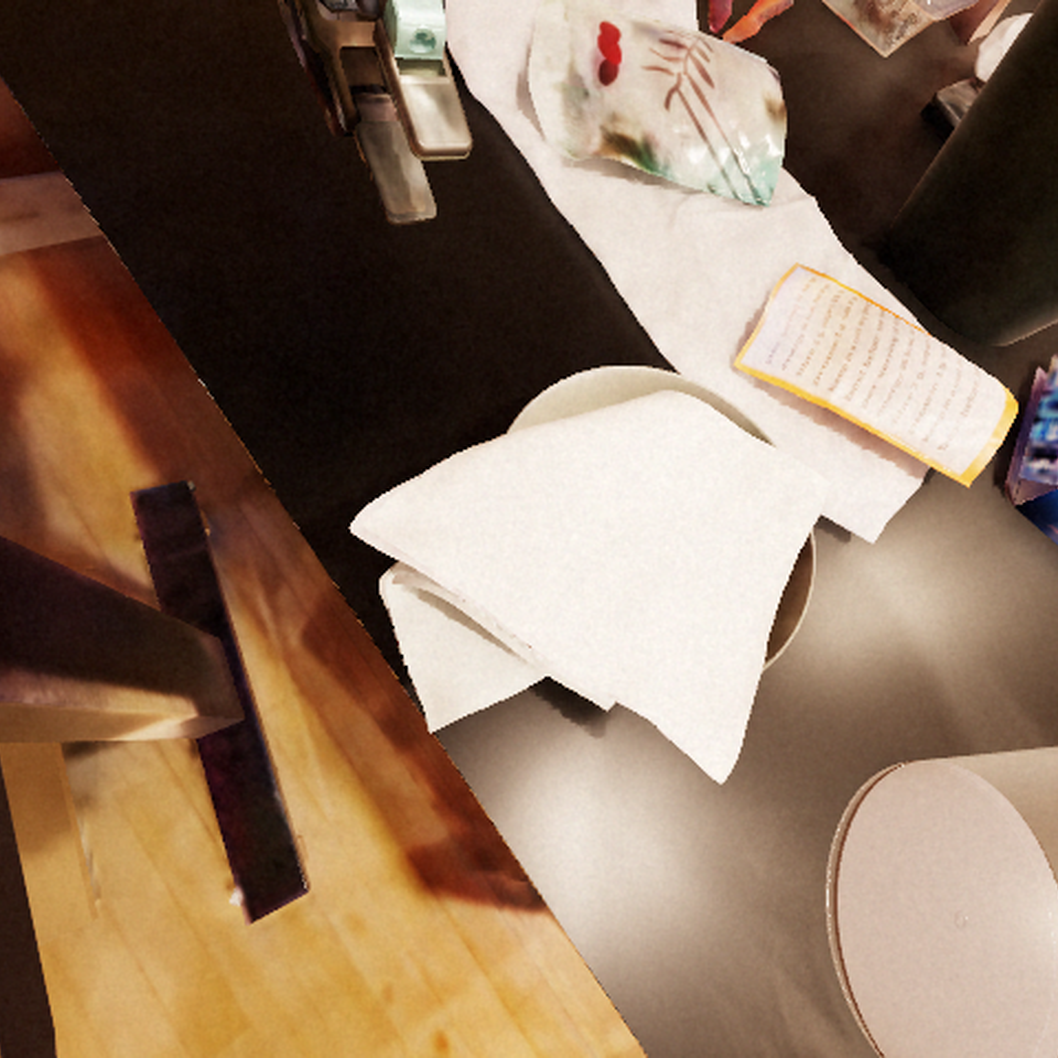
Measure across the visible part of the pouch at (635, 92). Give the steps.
Physical size ~ 20.8 cm
Edges: (529, 66), (786, 129)
Size in the image = sqrt((786 - 529)**2 + (129 - 66)**2) = 265 px
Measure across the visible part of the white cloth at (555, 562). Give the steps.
Physical size ~ 18.5 cm
Edges: (350, 527), (779, 600)
Size in the image = sqrt((779 - 350)**2 + (600 - 527)**2) = 435 px
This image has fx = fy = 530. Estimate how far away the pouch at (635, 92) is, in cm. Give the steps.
Depth = focal length * physical size / size in the image = 530 * 20.8 / 265 = 41.6 cm
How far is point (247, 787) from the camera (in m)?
0.74
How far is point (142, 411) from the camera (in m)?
0.94
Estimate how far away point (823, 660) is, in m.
0.32
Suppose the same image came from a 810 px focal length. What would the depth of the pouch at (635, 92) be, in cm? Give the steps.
Depth = focal length * physical size / size in the image = 810 * 20.8 / 265 = 63.6 cm
